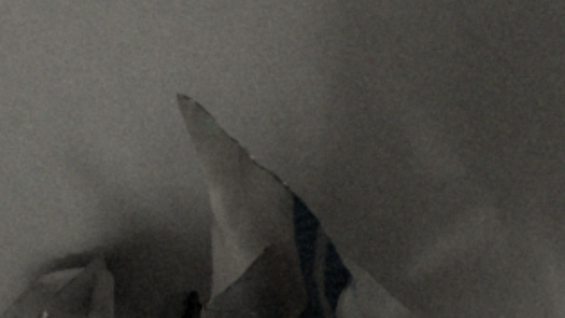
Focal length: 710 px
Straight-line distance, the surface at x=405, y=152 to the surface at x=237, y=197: 13.9 centimetres.
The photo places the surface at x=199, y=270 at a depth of 30.3 centimetres.
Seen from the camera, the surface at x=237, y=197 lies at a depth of 15.3 centimetres.
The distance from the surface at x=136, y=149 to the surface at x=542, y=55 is 15.2 centimetres.
